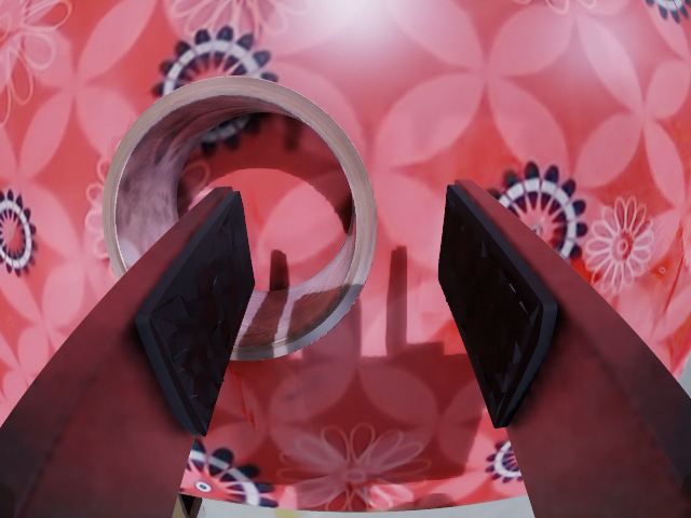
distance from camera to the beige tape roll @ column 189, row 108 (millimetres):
93
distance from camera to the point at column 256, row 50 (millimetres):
124
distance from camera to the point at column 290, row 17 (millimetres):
121
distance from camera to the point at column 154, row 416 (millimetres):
37
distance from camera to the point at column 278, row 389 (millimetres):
171
